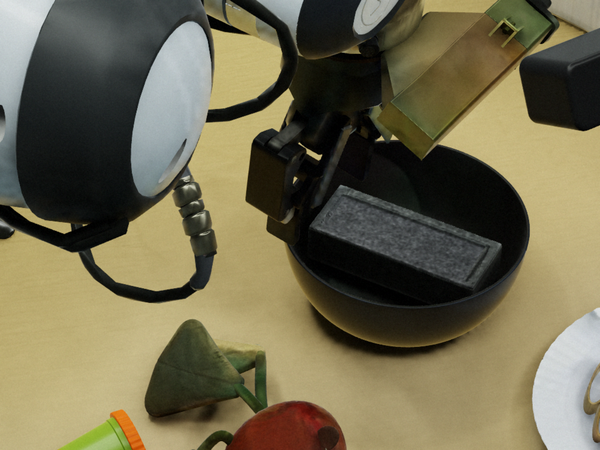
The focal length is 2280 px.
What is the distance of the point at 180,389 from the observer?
4.882 feet

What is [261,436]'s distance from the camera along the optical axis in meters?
1.40

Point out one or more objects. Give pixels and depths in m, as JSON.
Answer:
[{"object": "tan band", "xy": [592, 407], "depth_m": 1.511}, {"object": "dark grey block", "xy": [350, 245], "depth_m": 1.566}]

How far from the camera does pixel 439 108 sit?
1.31m

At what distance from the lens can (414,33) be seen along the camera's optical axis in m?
1.35

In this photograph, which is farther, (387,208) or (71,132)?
(387,208)

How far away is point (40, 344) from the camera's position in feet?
5.12

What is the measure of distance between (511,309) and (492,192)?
8.4cm

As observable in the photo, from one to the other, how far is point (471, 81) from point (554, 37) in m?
0.51

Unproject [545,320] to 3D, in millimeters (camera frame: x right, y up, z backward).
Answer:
(171, -66, -1587)

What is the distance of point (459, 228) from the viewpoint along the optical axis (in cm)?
157.6

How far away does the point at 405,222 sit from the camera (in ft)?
5.18

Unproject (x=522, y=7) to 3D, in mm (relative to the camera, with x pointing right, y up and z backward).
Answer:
(135, 131, -1379)

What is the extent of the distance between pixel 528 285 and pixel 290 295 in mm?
169

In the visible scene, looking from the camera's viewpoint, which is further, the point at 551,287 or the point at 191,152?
the point at 551,287

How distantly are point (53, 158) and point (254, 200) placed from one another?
600mm

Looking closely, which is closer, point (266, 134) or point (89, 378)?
point (266, 134)

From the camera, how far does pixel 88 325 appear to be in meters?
1.57
